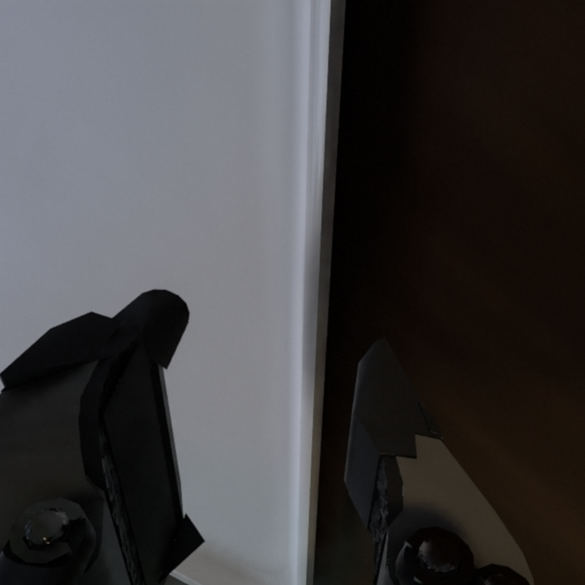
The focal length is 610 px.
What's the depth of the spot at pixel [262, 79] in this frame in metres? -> 0.120m
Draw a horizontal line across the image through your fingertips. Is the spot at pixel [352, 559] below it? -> yes
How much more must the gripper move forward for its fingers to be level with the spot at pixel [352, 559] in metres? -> 0.017m
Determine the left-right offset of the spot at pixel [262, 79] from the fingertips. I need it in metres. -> 0.002m to the left
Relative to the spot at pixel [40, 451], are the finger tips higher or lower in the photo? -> higher
